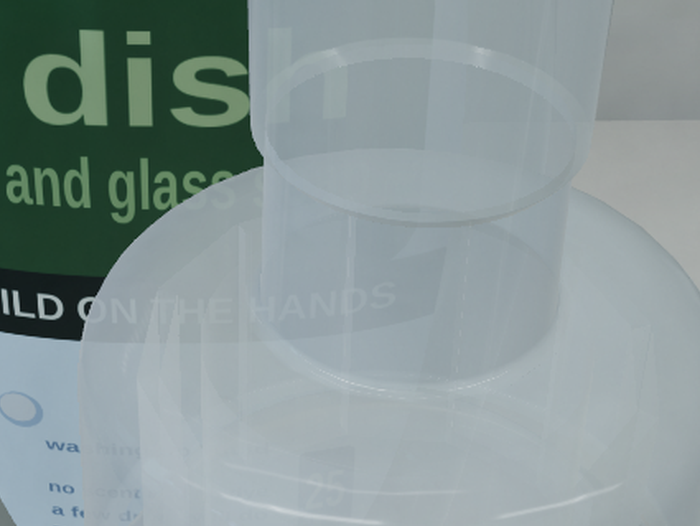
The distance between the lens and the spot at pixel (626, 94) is 0.368 m.
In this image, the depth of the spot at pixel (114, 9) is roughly 0.202 m.
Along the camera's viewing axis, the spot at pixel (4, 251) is 0.224 m out.
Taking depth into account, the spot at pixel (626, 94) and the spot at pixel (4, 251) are 0.175 m apart.
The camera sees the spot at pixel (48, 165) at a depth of 0.215 m.
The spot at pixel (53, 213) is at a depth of 0.219 m.
